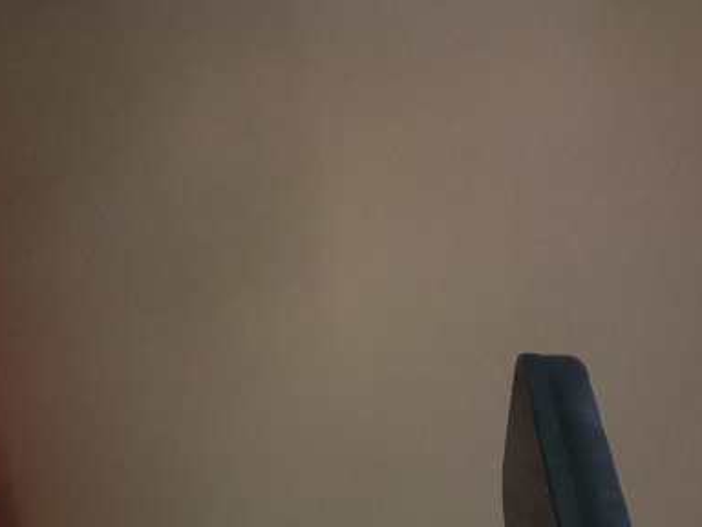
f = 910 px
Relative to the camera, pixel x=468, y=304 sits at a depth of 29.4 centimetres.
The camera sees pixel x=81, y=416 at a depth of 29.4 centimetres.
Seen from the camera, pixel x=0, y=425 lies at a depth of 29.4 centimetres.
